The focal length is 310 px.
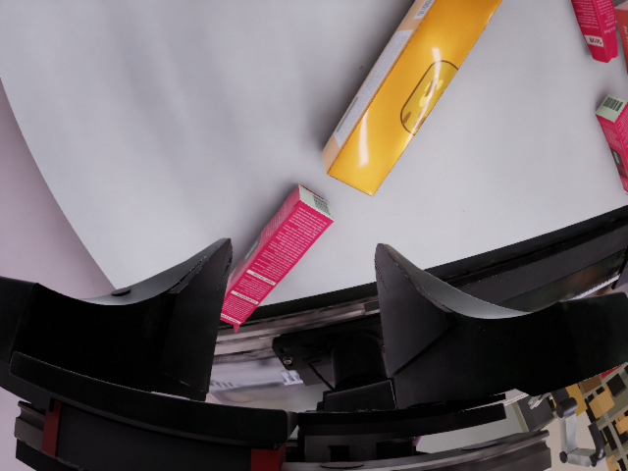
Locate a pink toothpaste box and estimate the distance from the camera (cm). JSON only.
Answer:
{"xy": [241, 296], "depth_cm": 28.7}

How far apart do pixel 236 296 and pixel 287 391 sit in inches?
9.95

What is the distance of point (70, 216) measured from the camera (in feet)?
0.837

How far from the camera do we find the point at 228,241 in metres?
0.143

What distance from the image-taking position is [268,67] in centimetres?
20.0

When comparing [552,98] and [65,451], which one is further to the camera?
[552,98]

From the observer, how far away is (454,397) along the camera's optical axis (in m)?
0.065

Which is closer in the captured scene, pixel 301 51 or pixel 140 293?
pixel 140 293

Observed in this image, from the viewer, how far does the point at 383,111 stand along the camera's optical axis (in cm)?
18.2

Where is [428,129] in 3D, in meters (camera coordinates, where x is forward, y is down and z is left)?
(0.234, -0.089, -0.095)

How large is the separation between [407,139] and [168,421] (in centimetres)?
20.4

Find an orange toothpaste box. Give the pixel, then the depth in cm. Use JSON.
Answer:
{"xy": [387, 112], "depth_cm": 18.3}

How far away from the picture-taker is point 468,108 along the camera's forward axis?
8.77 inches

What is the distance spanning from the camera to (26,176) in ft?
0.795

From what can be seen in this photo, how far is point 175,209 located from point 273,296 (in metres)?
0.142

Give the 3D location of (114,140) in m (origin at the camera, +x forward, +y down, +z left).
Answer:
(0.219, -0.082, 0.173)

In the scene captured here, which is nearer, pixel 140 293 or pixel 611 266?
pixel 140 293

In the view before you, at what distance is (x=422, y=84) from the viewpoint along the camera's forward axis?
6.78 inches

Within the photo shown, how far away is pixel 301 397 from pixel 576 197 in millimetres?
506
